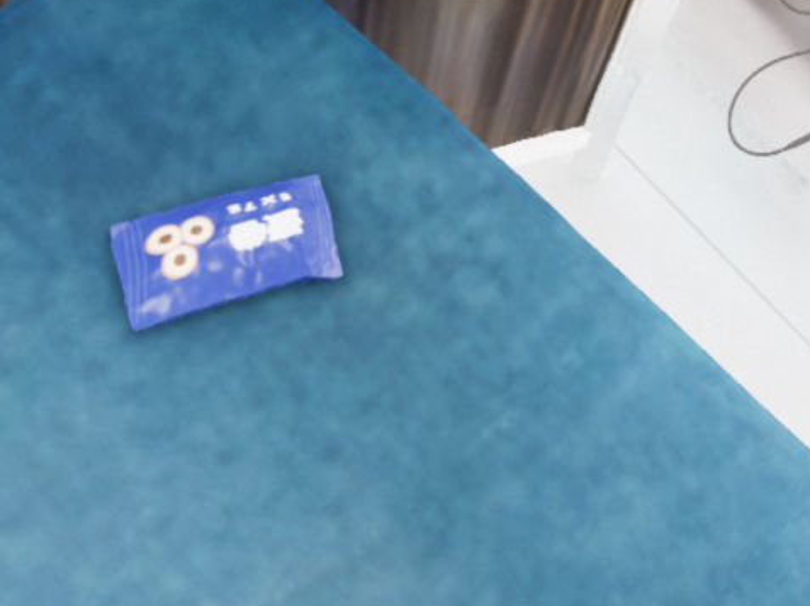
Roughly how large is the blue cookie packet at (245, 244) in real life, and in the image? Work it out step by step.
True size ~ 12.3 cm
Opposite edges: (120, 278), (332, 222)
Apparent size = sqrt((332 - 120)**2 + (278 - 222)**2) = 219 px
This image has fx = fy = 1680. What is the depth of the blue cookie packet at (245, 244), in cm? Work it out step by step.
Distance = focal length * true size / apparent size = 1680 * 12.3 / 219 = 94.4 cm
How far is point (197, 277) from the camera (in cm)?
92.7
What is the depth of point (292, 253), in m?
0.933
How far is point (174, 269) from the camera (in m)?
0.927
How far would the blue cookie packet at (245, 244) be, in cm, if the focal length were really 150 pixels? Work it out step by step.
Distance = focal length * true size / apparent size = 150 * 12.3 / 219 = 8.4 cm
